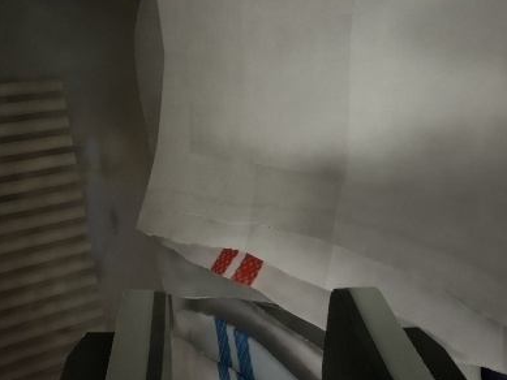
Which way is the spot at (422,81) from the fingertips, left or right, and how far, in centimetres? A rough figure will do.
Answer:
4 centimetres right.
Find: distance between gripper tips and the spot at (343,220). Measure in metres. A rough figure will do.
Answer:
0.05 metres in a straight line.
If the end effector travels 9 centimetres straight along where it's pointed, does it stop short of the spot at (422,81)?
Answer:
no
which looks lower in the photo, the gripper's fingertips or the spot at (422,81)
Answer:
In the photo, the gripper's fingertips appear lower than the spot at (422,81).
